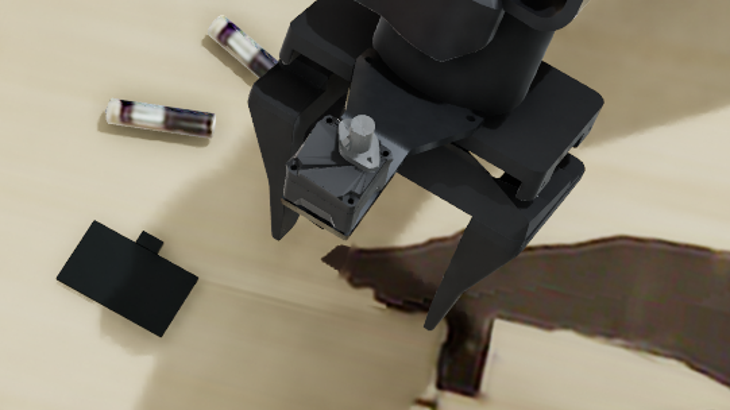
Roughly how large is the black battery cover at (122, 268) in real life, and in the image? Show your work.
True size ≈ 4.9 cm
Edge pixels: (78, 243), (184, 302)
Apparent size = √((184 − 78)² + (302 − 243)²) = 121 px
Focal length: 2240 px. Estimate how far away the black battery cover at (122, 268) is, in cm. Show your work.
Distance = focal length × true size / apparent size = 2240 × 4.9 / 121 = 90.7 cm
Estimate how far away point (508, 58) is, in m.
0.743
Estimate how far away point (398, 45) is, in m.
0.752
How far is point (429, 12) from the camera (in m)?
0.728
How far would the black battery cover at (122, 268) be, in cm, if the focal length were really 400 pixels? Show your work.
Distance = focal length × true size / apparent size = 400 × 4.9 / 121 = 16.2 cm
